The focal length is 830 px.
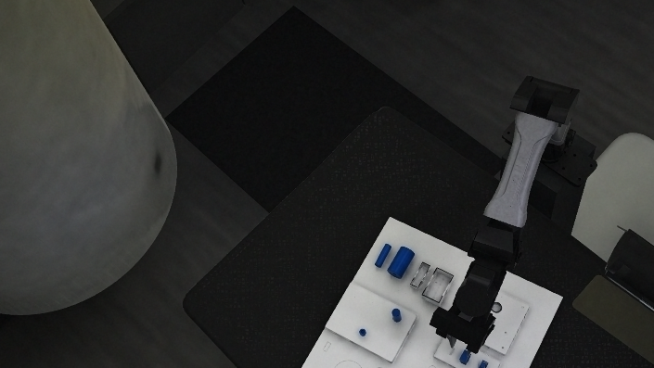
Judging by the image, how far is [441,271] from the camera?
5.418 ft

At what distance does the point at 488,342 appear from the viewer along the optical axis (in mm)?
1579

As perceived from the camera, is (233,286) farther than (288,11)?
No

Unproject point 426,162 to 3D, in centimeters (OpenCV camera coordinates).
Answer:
(21.4, -4.6, 178.9)

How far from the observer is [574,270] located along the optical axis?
5.366 ft

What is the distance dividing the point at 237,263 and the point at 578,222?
991mm

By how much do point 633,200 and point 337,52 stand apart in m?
1.13

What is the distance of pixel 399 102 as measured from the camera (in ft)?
8.98

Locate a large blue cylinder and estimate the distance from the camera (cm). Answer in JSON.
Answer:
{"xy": [401, 263], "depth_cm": 165.3}

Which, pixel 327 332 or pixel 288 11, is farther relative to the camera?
pixel 288 11

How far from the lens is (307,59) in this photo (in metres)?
2.87

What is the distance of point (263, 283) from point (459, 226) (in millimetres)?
421

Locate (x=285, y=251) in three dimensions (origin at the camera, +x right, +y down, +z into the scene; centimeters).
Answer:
(-8.7, 14.2, 174.3)

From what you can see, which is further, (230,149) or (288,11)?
(288,11)

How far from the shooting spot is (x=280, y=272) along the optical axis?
1.72 m

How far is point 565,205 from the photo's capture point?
186.7 cm

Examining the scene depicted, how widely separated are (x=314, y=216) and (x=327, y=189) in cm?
6.7

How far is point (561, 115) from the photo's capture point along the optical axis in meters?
1.31
